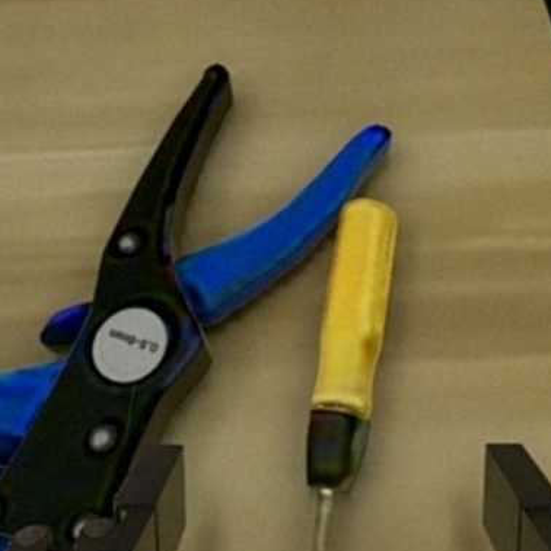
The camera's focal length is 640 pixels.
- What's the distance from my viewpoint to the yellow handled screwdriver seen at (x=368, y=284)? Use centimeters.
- ~19.1 cm
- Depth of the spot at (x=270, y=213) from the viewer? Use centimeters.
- ~22.7 cm
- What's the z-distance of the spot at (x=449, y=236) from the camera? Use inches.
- ~8.6 in
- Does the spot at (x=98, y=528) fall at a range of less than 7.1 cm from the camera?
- No
